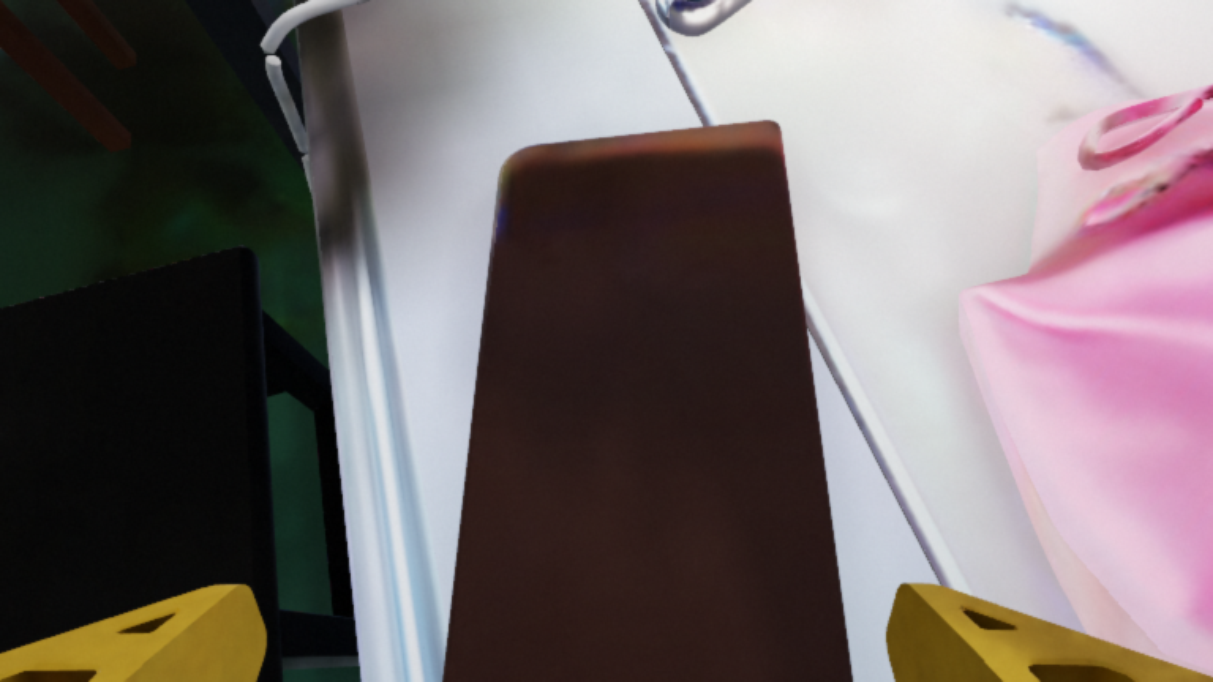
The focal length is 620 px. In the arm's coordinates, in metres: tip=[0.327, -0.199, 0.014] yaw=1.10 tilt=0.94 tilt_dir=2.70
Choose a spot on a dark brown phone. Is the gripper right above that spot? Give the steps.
Dark brown phone: at (700, 507)
Where the gripper would land: (588, 611)
Offset right in the image ≈ 0.023 m
Offset up in the image ≈ 0.019 m
Image right, in the arm's axes = (cos(yaw), sin(yaw)) = (cos(1.10), sin(1.10)) = (0.454, 0.891)
Image up, in the arm's axes = (-sin(yaw), cos(yaw)) = (-0.891, 0.454)
Move = offset right × image right + offset up × image up = 0.023 × (0.454, 0.891) + 0.019 × (-0.891, 0.454) = (-0.006, 0.029) m
Goal = tip + move = (0.327, -0.199) + (-0.006, 0.029) = (0.321, -0.170) m
Distance to move = √((-0.006)² + 0.029²) = 0.030 m
Lined up (within 0.02 m)? 0.030 ≥ 0.02, so no
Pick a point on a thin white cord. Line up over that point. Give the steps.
Thin white cord: at (285, 26)
Where the gripper would land: (588, 611)
Offset right in the image ≈ -0.103 m
Offset up in the image ≈ 0.178 m
Image right, in the arm's axes = (cos(yaw), sin(yaw)) = (cos(1.10), sin(1.10)) = (0.454, 0.891)
Image up, in the arm's axes = (-sin(yaw), cos(yaw)) = (-0.891, 0.454)
Move = offset right × image right + offset up × image up = -0.103 × (0.454, 0.891) + 0.178 × (-0.891, 0.454) = (-0.205, -0.011) m
Goal = tip + move = (0.327, -0.199) + (-0.205, -0.011) = (0.122, -0.210) m
Distance to move = √((-0.205)² + (-0.011)²) = 0.205 m
Lined up already (within 0.02 m)? 0.205 ≥ 0.02, so no
